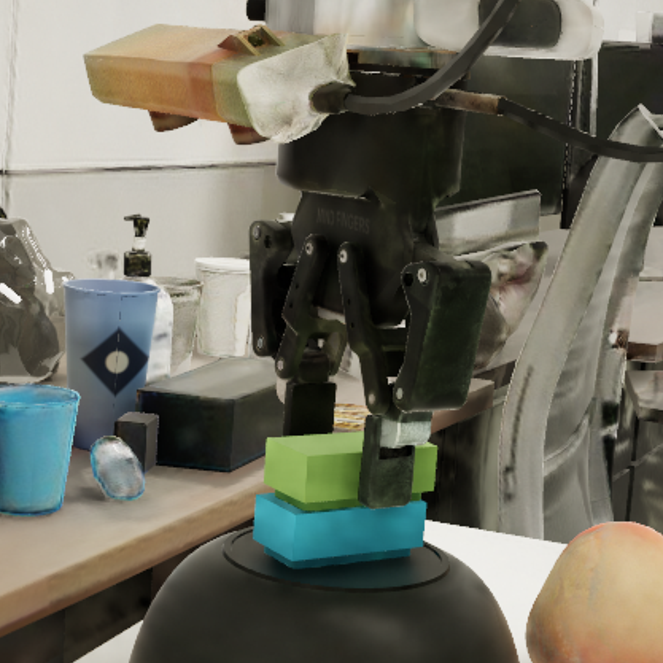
[request] Is the blue building block toy near column 296, row 530 nearer the camera than the point at column 253, row 382 is? Return JSON.
[reply] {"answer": true}
[request] Pick the farther one: the peach toy fruit near column 624, row 651 or the point at column 13, row 616. Return JSON.
[reply] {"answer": "point at column 13, row 616"}
[request] Which is the more faraway one, the point at column 581, row 236 or the blue cup near column 37, row 477? Return JSON.
[reply] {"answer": "point at column 581, row 236"}
[request] Guess how far the point at column 644, row 175 is from the lens. Give it in metres. Return JSON.
[reply] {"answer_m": 2.011}
